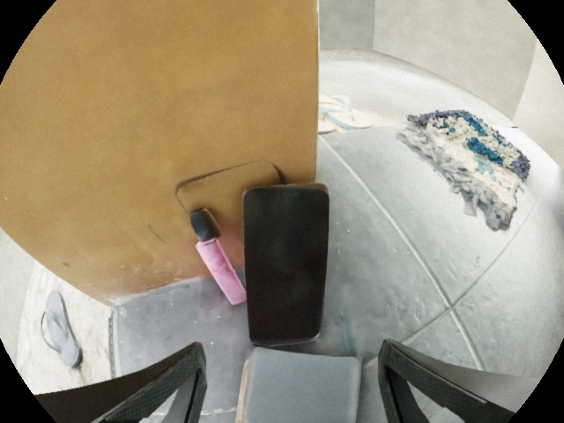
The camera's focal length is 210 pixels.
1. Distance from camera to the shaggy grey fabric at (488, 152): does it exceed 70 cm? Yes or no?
No
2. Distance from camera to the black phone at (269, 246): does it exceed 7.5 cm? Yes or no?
Yes
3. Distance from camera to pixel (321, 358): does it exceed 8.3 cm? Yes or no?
Yes
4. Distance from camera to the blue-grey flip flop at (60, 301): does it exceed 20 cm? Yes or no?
Yes
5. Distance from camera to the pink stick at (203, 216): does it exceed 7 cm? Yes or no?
Yes
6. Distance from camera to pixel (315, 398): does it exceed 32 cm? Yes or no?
No
